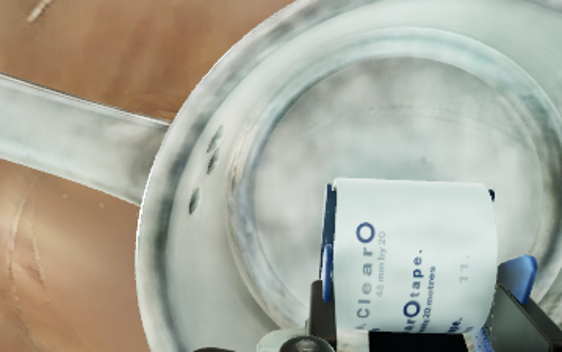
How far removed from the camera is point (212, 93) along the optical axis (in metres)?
0.131

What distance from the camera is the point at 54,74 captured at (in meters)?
0.217

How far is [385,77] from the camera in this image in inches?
7.93

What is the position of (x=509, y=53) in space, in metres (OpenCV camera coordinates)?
(0.078, -0.042, 0.183)

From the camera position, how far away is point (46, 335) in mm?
241

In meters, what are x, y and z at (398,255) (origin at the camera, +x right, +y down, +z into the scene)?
(0.034, 0.023, 0.156)

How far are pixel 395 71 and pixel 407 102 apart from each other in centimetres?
1.2

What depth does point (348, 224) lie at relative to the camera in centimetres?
15.7

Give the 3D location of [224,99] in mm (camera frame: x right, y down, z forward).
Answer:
(-13, -18, 134)

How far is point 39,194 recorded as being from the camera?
8.96 inches

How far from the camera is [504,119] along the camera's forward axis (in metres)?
0.201

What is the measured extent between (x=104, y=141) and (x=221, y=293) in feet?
0.236

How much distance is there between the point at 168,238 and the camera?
5.66 inches

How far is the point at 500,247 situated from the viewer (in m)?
0.212
